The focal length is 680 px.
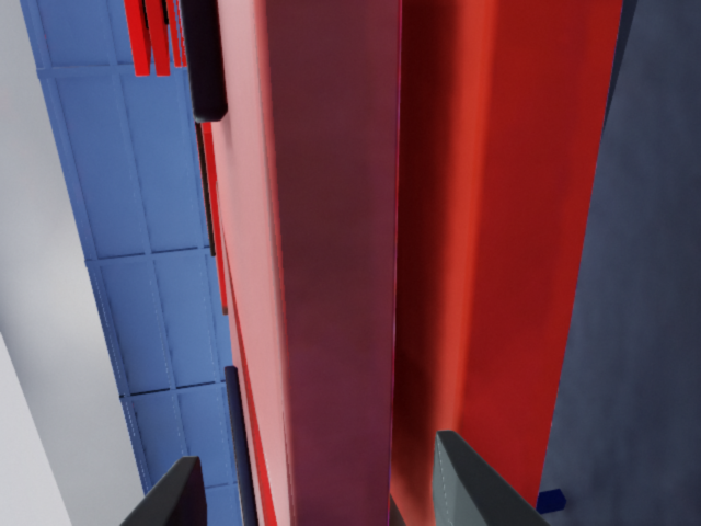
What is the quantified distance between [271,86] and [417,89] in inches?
1.42

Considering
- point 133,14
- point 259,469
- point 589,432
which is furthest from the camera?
point 589,432

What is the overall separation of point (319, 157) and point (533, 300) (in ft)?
0.142

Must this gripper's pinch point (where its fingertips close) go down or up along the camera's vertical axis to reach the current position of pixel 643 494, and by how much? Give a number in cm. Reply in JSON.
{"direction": "down", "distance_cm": 47.1}

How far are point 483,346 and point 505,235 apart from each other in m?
0.021

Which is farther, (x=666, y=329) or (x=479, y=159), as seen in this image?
(x=666, y=329)

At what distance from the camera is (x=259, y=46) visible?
9.2cm

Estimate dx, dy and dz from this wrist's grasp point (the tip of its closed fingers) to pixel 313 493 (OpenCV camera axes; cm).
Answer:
(-0.2, 1.0, 1.8)

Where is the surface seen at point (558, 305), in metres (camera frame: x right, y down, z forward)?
(0.035, 0.007, 0.115)

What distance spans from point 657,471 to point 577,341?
36.4 centimetres

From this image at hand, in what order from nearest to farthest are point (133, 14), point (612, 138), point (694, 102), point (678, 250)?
point (133, 14) → point (694, 102) → point (678, 250) → point (612, 138)

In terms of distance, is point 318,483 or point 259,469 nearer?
point 318,483

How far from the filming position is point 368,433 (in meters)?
0.127

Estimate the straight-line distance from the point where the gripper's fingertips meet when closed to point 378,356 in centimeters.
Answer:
2.2

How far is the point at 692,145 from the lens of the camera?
121.9cm

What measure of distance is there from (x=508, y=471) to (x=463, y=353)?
32 mm

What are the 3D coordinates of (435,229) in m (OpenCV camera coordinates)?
(0.015, -0.006, 0.121)

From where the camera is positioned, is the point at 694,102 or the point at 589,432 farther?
the point at 589,432

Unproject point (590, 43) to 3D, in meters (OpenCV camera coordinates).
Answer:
(0.033, -0.030, 0.095)

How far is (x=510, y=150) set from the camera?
100 mm

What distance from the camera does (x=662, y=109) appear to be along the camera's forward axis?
4.225ft

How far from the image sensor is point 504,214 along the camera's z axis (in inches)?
4.11

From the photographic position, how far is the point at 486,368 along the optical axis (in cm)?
11.8

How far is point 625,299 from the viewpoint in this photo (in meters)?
1.473

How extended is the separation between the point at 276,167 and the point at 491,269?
1.47 inches

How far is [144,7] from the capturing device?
1.044m

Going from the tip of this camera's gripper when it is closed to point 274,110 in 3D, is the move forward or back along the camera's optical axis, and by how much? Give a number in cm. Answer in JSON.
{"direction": "back", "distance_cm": 1.8}
